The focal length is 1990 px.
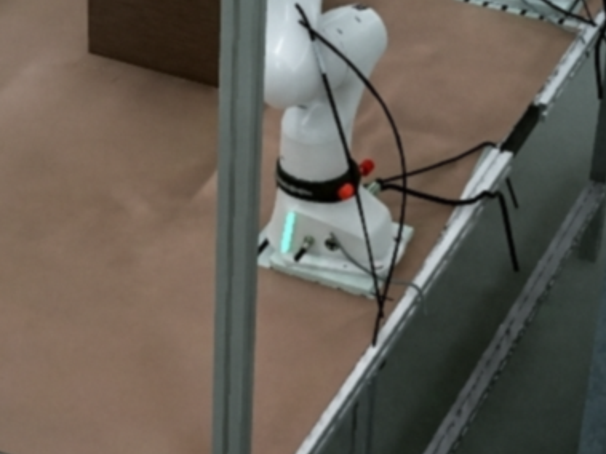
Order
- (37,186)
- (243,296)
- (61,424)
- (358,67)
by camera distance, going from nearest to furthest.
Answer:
(243,296)
(61,424)
(358,67)
(37,186)

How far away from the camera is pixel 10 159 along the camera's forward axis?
3420 millimetres

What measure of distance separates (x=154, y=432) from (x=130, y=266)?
41.3 cm

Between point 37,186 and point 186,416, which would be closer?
point 186,416

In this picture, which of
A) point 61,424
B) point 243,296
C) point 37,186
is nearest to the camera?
point 243,296

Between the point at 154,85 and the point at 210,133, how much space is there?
7.73 inches

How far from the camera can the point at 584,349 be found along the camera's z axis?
427.8 cm

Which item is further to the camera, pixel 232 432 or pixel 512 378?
pixel 512 378

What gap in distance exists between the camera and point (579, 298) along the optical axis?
4.434m

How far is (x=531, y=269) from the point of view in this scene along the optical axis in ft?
14.828

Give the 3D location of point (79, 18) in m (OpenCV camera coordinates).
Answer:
(-0.435, -0.405, 3.857)

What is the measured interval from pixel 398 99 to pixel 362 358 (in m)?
0.776

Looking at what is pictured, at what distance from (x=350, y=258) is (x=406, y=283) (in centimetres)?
10.1

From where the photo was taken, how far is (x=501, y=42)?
3.844 metres

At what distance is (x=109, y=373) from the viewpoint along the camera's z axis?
293.9 cm

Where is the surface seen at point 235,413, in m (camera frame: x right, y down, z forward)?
(-0.085, 0.236, 2.530)

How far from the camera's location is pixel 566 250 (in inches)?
165.62

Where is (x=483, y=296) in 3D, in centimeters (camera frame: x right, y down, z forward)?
(40.0, 15.4, 442.4)

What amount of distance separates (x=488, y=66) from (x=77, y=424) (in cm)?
128.3

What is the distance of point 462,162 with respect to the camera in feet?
11.392

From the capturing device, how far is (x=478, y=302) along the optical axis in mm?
4403

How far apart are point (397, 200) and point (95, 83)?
64.9 cm

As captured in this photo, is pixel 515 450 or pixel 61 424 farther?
pixel 515 450
